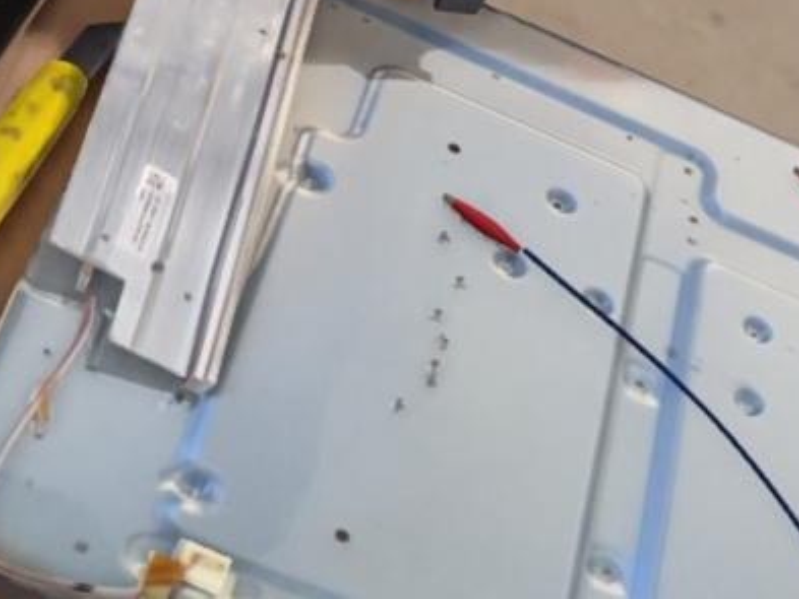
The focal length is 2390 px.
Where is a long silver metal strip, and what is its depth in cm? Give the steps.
Location: (198, 65)
Edge pixels: (118, 47), (292, 94)
Size in pixels = sqrt((292 - 118)**2 + (94 - 47)**2) = 180 px
Actual size ~ 8.6 cm
Distance = focal length * actual size / size in pixels = 2390 * 8.6 / 180 = 114.2 cm
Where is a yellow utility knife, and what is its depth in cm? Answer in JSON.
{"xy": [37, 122], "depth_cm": 105.7}
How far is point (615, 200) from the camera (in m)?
1.158
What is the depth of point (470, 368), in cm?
103.8
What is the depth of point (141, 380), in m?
0.960
